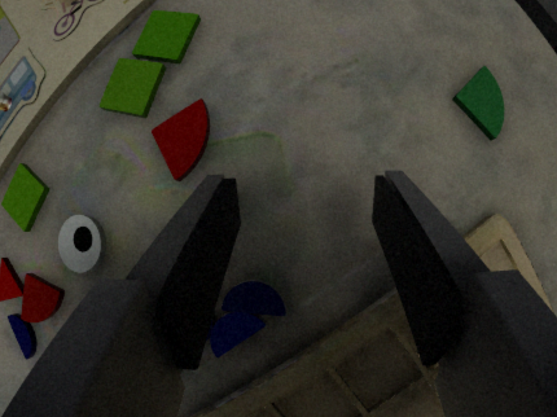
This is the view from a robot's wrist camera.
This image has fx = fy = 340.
**Question:** Could you estimate how far the point at (403, 36) is from the fingertips of the gripper?
**Answer:** Approx. 10.3cm

**Question:** How far forward must the end effector still travel before its fingertips draw even with the green square at (139, 88)?
**Answer:** Approx. 6.6cm

**Question:** Find the gripper displacement, left-right and up-down in the camera view, that aligns it with the red quarter circle at (183, 141).
**Answer:** Left by 4.7cm / up by 0.2cm

**Question:** Should you shift left or right to be lined up with the green square at (139, 88)?
**Answer:** Left

